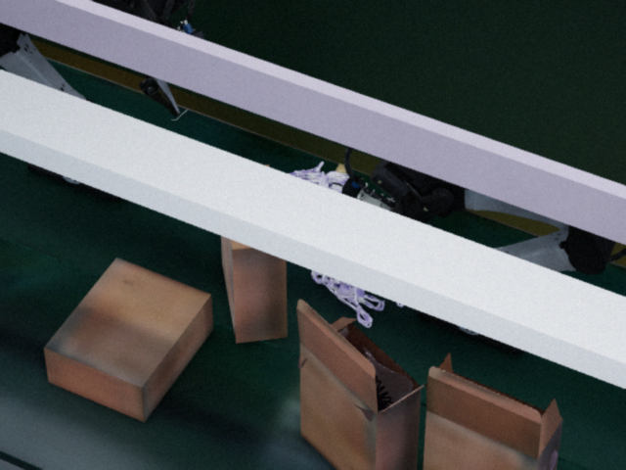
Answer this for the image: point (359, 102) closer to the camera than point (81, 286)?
yes
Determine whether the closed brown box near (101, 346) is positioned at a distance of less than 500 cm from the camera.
yes
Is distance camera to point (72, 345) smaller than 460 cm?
yes
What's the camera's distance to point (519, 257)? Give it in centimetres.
343
